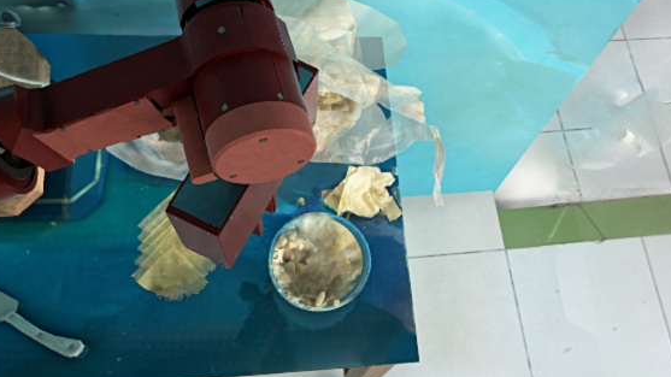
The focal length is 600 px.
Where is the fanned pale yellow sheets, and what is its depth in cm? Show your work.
Pixel: (170, 284)
Edges: (154, 263), (187, 296)
Span in pixels = sqrt((187 - 154)^2 + (296 - 263)^2) = 47 px
True span: about 5.8 cm
Depth = focal length * true span / span in pixels = 600 * 5.8 / 47 = 74.0 cm
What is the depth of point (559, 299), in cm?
159.5
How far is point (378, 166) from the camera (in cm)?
80.9
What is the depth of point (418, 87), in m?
1.135
